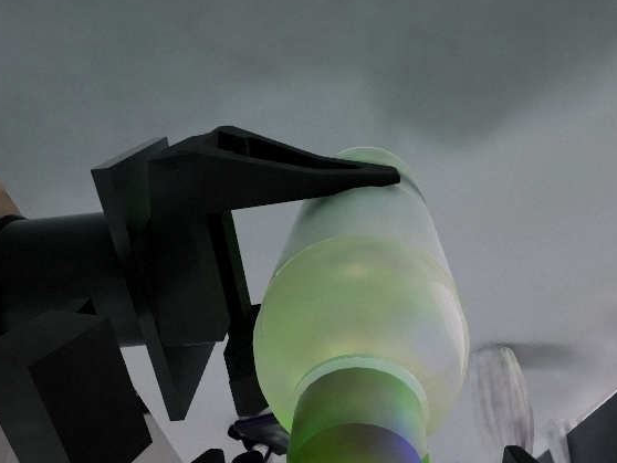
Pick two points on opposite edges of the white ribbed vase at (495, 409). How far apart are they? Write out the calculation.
True span ~ 6.1 cm
Endpoints: (472, 415), (530, 401)
Apparent span = sqrt((530 - 472)**2 + (415 - 401)**2) = 60 px
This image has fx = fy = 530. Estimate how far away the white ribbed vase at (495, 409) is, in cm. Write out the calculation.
Distance = focal length * true span / apparent span = 530 * 6.1 / 60 = 53.9 cm
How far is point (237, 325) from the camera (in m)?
0.24
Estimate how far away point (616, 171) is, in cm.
36.5
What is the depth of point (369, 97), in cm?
31.3
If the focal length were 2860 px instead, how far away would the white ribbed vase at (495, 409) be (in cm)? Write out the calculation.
Distance = focal length * true span / apparent span = 2860 * 6.1 / 60 = 290.8 cm
